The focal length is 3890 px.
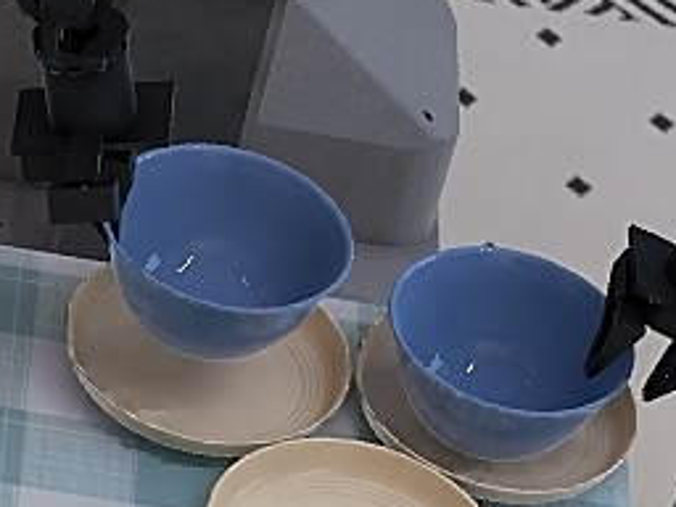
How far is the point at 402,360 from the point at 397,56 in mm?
524

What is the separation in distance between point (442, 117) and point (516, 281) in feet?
1.33

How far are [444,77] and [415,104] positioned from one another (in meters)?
0.08

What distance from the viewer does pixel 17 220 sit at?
304.9 centimetres

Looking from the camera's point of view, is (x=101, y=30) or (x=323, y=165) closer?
(x=101, y=30)

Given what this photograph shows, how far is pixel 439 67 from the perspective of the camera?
3.13 m

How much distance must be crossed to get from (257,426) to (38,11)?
1.180 feet

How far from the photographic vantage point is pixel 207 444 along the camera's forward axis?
8.424ft

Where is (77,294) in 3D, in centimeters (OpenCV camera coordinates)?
(-17.8, 2.8, 265.4)

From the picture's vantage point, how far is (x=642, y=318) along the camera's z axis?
257.9 centimetres

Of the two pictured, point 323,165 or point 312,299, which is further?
point 323,165

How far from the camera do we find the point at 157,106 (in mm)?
2511

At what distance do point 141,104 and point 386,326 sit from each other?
0.955 feet

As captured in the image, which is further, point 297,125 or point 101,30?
point 297,125

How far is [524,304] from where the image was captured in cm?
269.9

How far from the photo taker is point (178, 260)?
2641 millimetres

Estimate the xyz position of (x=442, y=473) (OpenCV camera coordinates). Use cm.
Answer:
(6.9, 14.7, 259.5)

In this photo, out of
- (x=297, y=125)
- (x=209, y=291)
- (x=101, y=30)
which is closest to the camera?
(x=101, y=30)

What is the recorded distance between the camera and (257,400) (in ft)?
8.68

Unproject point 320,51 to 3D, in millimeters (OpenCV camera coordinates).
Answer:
(-13, -157, 3026)

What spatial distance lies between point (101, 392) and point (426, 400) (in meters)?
0.22

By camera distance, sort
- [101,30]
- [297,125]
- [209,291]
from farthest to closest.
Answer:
[297,125] → [209,291] → [101,30]

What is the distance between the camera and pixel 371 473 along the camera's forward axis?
8.537 ft
